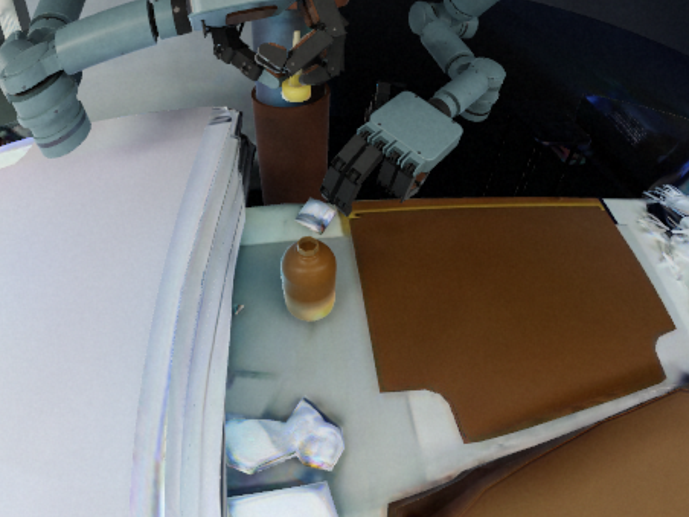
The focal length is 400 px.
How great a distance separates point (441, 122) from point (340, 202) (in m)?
0.18

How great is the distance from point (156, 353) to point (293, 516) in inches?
8.75

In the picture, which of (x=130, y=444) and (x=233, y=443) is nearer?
(x=130, y=444)

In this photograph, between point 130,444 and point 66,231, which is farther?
point 66,231

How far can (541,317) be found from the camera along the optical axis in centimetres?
55.2

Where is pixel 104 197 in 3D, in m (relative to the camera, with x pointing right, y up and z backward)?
(-0.271, 0.072, -0.395)

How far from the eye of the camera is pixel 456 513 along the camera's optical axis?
32.6cm

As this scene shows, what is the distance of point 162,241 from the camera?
0.36 m

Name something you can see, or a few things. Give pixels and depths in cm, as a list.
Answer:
- small crumpled paper (310, 215): 64.0 cm
- amber bottle (313, 260): 45.8 cm
- flat brown panel (503, 284): 58.8 cm

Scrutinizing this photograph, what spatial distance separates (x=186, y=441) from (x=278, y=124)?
58.2 centimetres

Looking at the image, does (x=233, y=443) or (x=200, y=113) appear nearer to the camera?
(x=233, y=443)

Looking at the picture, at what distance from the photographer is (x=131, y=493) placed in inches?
8.52

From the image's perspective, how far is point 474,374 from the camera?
0.49m

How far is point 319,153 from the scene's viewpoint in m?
0.81

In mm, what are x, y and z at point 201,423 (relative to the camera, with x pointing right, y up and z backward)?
(-141, -159, -352)

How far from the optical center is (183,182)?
1.350ft

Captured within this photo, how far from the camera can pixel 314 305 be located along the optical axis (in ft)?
1.63

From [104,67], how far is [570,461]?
1717 mm
